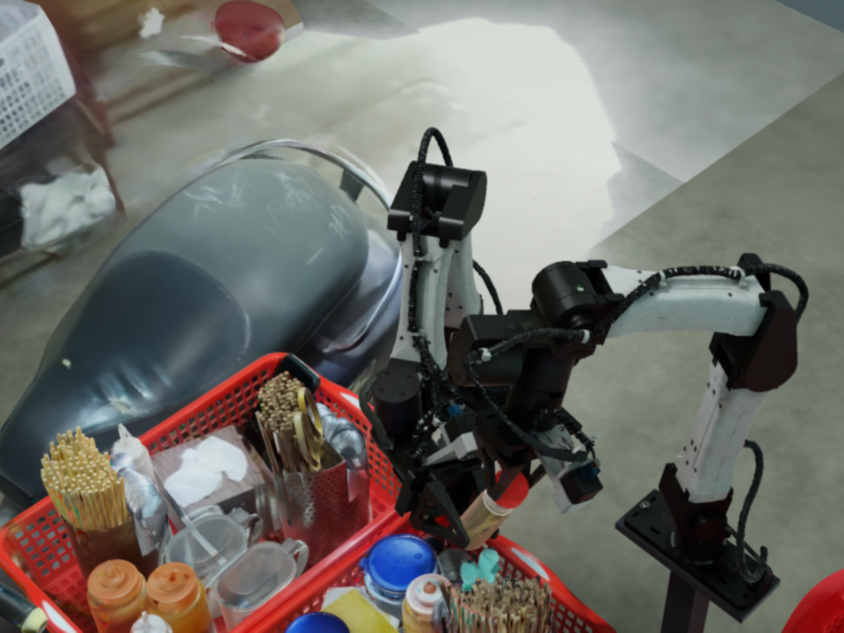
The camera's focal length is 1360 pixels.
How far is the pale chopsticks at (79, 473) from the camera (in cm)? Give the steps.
Physical size ~ 12.7 cm
Edge pixels: (58, 433), (110, 528)
Apparent size = sqrt((110 - 58)**2 + (528 - 433)**2) = 108 px
Distance = focal length * physical size / apparent size = 1360 * 12.7 / 108 = 159.9 cm
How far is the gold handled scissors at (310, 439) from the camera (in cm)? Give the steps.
Physical size ~ 10.4 cm
Edge pixels: (302, 387), (316, 471)
Apparent size = sqrt((316 - 302)**2 + (471 - 387)**2) = 85 px
Distance = focal length * physical size / apparent size = 1360 * 10.4 / 85 = 166.4 cm
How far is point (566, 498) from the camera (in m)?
1.384
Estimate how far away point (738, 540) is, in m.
1.603
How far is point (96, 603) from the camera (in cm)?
155.9
